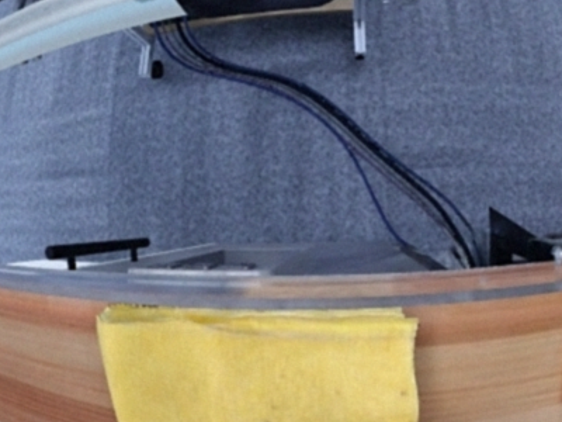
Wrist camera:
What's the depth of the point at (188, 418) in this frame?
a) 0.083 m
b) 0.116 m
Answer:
b
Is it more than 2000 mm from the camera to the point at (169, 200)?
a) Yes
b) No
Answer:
b
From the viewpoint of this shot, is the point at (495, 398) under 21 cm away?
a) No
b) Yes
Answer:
b
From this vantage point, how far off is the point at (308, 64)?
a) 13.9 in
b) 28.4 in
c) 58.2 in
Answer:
b
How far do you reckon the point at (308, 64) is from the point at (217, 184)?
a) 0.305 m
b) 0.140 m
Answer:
a
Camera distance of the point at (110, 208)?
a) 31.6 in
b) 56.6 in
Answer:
a
